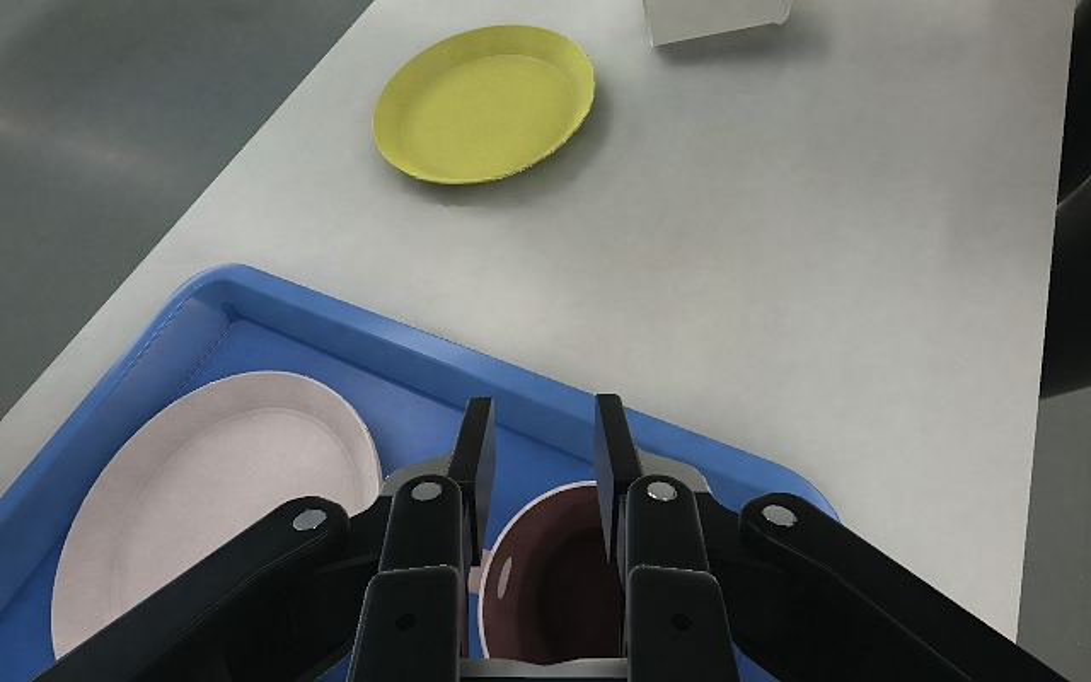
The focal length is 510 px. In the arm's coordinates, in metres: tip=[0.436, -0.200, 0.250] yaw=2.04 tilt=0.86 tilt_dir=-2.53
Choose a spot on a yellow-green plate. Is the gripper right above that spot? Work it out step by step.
Yellow-green plate: at (474, 79)
Spot straight below the gripper: (592, 514)
Error right in the image ≈ -0.086 m
Error up in the image ≈ 0.365 m
Image right, in the arm's axes = (cos(yaw), sin(yaw)) = (cos(2.04), sin(2.04)) = (-0.452, 0.892)
Image up, in the arm's axes = (-sin(yaw), cos(yaw)) = (-0.892, -0.452)
Move = error right * image right + error up * image up = -0.086 * (-0.452, 0.892) + 0.365 * (-0.892, -0.452) = (-0.287, -0.242) m
New position = tip + move = (0.436, -0.200) + (-0.287, -0.242) = (0.149, -0.442) m
Length of the move = sqrt((-0.287)^2 + (-0.242)^2) = 0.375 m
Lined up (within 0.02 m)? 0.375 >= 0.02, so no
